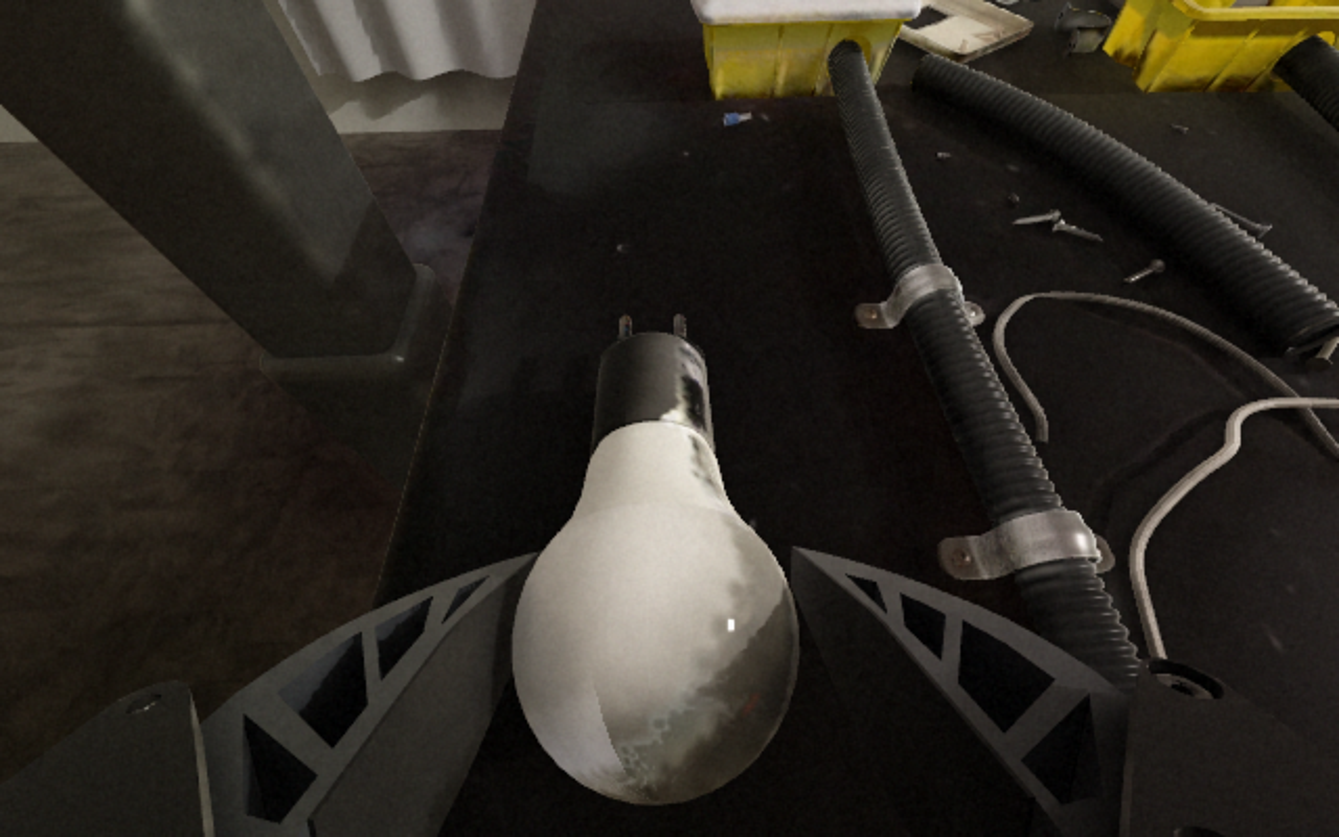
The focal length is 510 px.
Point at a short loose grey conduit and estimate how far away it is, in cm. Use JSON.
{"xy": [1258, 291], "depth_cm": 19.8}
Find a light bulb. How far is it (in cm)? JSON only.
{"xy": [607, 624], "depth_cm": 8.3}
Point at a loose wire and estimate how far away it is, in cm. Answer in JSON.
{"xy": [1206, 333], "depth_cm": 19.9}
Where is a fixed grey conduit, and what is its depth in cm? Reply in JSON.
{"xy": [1009, 457], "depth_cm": 15.6}
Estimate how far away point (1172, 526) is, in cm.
16.4
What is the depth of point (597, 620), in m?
0.084
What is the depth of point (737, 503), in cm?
16.9
